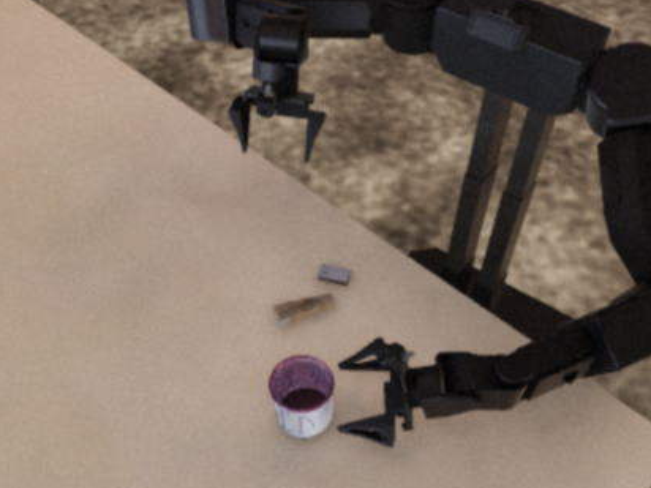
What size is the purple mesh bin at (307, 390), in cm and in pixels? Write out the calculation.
Physical size ≈ 11.9 cm
Edge pixels: (301, 355), (301, 437)
Size in pixels = 437 − 355 = 82 px
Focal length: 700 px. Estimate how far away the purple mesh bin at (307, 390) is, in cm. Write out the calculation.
Distance = focal length × physical size / size in pixels = 700 × 11.9 / 82 = 101.6 cm
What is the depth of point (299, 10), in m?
1.08
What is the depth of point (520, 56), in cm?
112.3
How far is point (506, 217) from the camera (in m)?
1.56
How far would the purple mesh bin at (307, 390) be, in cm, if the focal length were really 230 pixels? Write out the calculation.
Distance = focal length × physical size / size in pixels = 230 × 11.9 / 82 = 33.4 cm
